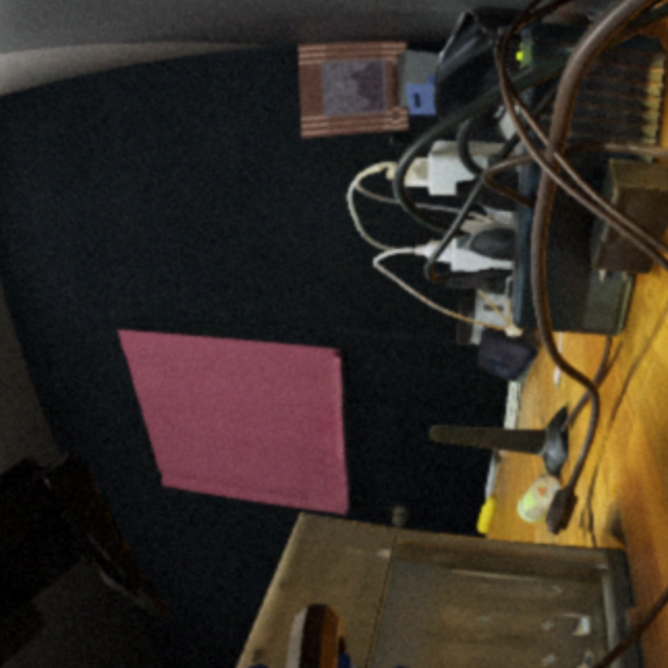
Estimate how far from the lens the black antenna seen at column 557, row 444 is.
I'd say 43.8 centimetres.
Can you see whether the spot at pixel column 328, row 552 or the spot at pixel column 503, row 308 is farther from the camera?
The spot at pixel column 503, row 308 is the more distant one.
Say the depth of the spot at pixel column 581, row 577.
Somewhere near 24.3 centimetres.
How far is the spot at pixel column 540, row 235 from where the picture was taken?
About 21.3 centimetres from the camera.
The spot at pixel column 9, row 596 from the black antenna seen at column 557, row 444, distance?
Just about 42.0 centimetres.
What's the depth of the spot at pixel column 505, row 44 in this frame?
Roughly 18.3 centimetres.
